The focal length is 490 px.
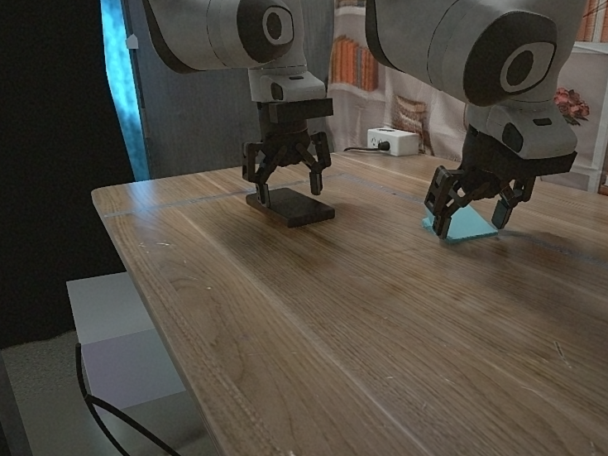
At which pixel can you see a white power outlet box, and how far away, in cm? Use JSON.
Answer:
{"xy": [385, 142], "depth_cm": 119.1}

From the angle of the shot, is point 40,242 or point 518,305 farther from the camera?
point 40,242

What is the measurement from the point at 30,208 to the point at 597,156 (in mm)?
1952

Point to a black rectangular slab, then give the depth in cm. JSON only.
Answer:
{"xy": [299, 208], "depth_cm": 77.6}

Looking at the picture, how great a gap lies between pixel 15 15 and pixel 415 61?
1.848m

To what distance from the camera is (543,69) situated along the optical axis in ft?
1.467

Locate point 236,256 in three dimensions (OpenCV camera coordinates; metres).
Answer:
(-0.086, 0.037, 0.652)

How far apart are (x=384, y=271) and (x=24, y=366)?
1.891 metres

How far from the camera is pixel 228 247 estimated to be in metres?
0.681

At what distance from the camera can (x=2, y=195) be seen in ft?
6.387

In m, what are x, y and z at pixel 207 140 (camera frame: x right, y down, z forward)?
(-0.439, -0.402, 2.309)

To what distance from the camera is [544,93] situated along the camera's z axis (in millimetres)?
496

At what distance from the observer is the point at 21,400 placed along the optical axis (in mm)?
1796

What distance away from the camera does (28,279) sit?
2061mm

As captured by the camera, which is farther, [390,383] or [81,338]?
[81,338]

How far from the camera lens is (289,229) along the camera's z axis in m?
0.735

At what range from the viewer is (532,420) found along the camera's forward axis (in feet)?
1.098

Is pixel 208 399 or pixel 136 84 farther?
pixel 136 84

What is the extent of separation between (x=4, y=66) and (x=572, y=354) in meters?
2.053
